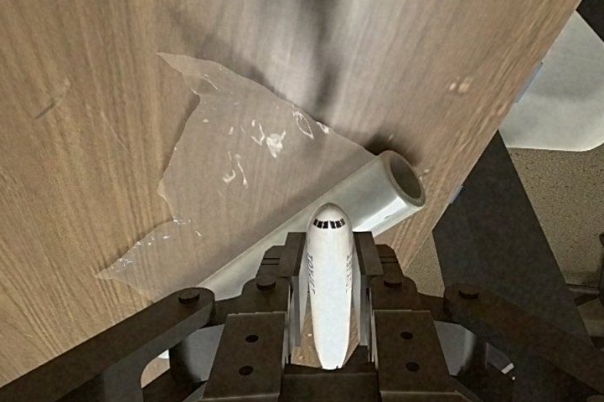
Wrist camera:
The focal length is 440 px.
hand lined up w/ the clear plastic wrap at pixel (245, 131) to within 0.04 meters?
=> Nope
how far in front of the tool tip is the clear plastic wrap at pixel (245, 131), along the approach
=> 0.131 meters
